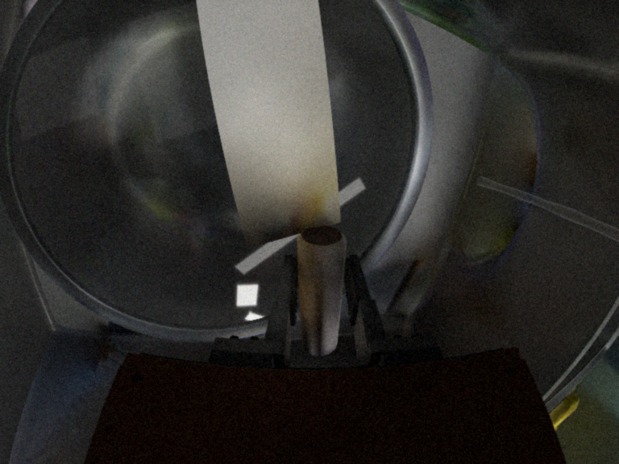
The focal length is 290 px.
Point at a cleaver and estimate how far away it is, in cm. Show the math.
Pixel: (296, 152)
Endpoints: (230, 181), (336, 167)
Apparent size = √((336 − 230)² + (181 − 167)²) = 107 px
Real size ≈ 5.5 cm
Depth = focal length × real size ÷ apparent size = 290 × 5.5 ÷ 107 = 14.9 cm
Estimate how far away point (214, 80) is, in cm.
10.9
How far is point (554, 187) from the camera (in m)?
0.20
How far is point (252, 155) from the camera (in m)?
0.13
